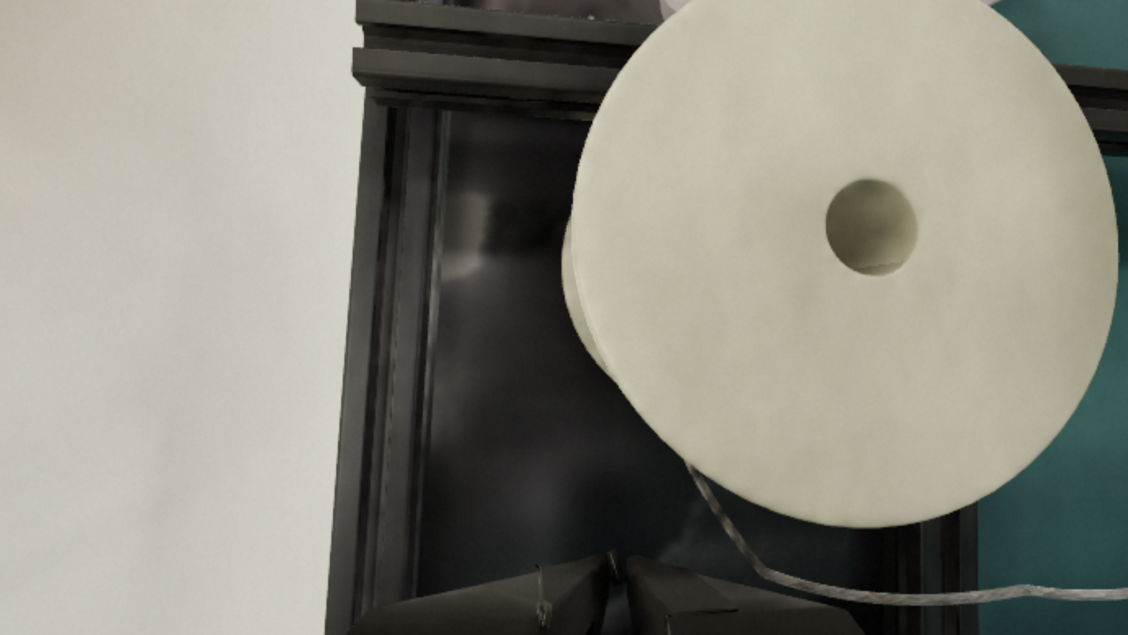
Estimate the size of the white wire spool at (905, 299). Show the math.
Real span ≈ 9.9 cm
Edge pixels: (646, 40), (1049, 443)
Span in the image = sqrt((1049 - 646)^2 + (443 - 40)^2) = 570 px
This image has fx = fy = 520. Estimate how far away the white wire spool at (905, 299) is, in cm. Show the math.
Distance from the camera = focal length * real span / span in the image = 520 * 9.9 / 570 = 9.0 cm
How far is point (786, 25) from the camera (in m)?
0.092
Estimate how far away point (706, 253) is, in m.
0.086
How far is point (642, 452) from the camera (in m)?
0.170
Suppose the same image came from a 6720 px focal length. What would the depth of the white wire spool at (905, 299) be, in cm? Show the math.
Distance from the camera = focal length * real span / span in the image = 6720 * 9.9 / 570 = 116.7 cm
